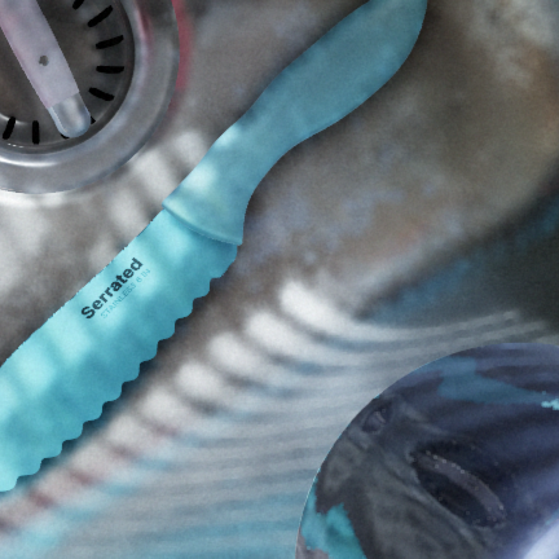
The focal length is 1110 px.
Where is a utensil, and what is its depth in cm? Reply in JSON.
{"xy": [23, 21], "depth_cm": 42.1}
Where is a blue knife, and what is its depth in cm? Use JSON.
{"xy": [312, 100], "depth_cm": 41.8}
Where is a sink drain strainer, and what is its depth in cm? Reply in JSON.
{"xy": [117, 141], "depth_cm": 43.2}
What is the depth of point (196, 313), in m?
0.431
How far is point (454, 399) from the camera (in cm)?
18.3
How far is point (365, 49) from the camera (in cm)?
42.0
